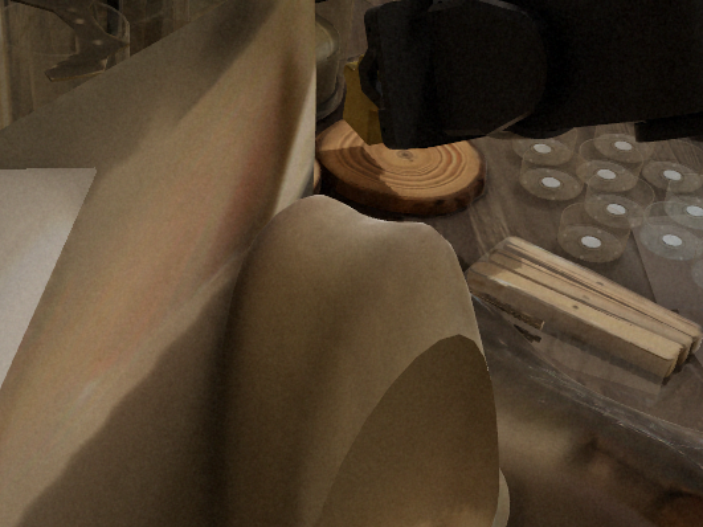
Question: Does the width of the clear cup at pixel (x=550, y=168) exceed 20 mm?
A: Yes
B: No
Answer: A: Yes

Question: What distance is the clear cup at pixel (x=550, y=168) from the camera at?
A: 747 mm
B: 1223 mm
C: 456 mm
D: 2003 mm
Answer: A: 747 mm

